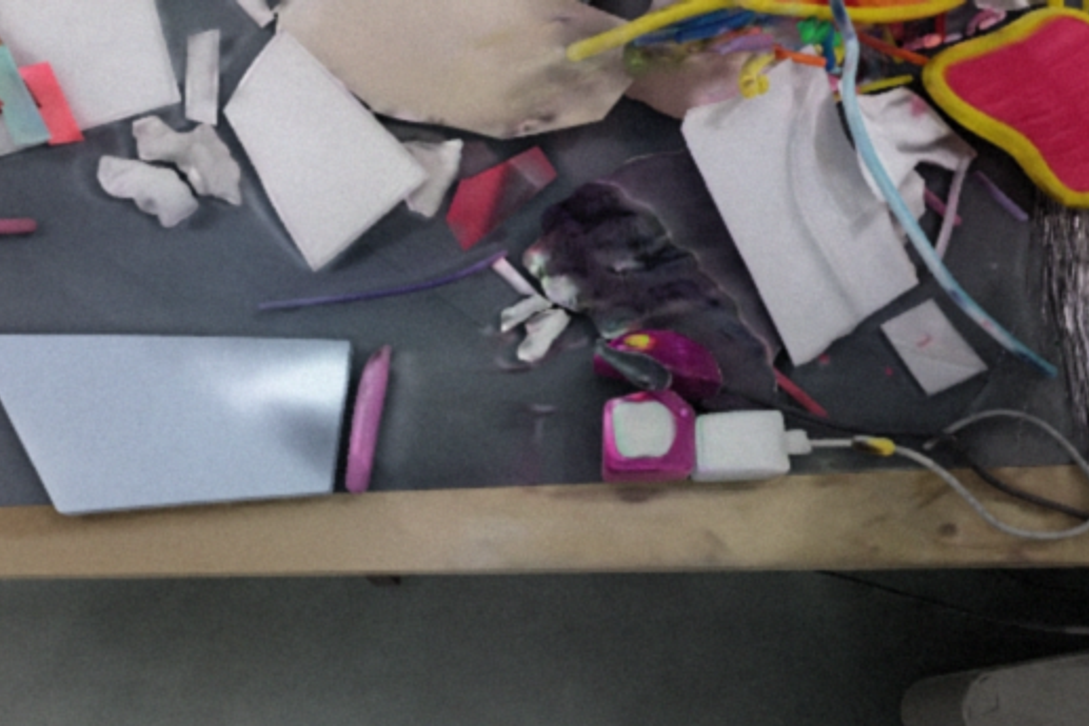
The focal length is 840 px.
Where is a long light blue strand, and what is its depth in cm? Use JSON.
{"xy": [913, 234], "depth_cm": 52.5}
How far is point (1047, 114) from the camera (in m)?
0.61
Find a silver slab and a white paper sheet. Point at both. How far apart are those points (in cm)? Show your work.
Silver slab: pixel (64, 415), depth ≈ 57.9 cm
White paper sheet: pixel (788, 171), depth ≈ 55.3 cm
Gap across the image ≈ 51.6 cm
Depth gap = 57.9 - 55.3 = 2.6 cm
Straight-line distance = √(gap across the image² + depth gap²) = √(51.6² + 2.6²) = 51.7 cm
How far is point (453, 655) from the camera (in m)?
1.25
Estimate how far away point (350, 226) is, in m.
0.63
